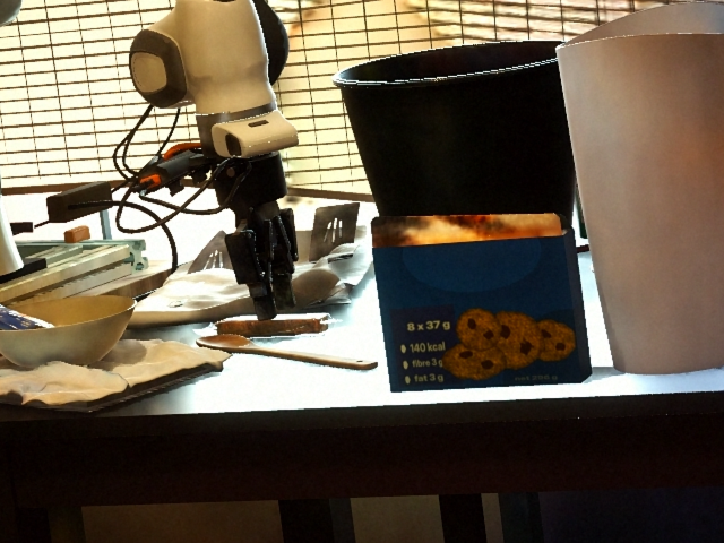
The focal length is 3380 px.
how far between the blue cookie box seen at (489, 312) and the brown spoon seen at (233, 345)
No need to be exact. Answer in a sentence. The actual distance between the blue cookie box seen at (489, 312) and the brown spoon seen at (233, 345) is close to 0.5 m.
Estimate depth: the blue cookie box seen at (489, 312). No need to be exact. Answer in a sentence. The blue cookie box seen at (489, 312) has a depth from the camera of 3.2 m.
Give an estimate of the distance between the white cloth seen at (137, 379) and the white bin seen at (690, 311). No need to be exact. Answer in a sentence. From the white cloth seen at (137, 379) to the white bin seen at (690, 311) it is 0.6 m.
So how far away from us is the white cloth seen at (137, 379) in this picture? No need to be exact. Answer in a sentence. The white cloth seen at (137, 379) sits 3.4 m from the camera.
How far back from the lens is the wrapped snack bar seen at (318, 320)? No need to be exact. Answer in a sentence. The depth of the wrapped snack bar seen at (318, 320) is 3.6 m.
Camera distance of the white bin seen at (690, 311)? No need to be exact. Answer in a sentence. Measured from the camera, the white bin seen at (690, 311) is 3.2 m away.
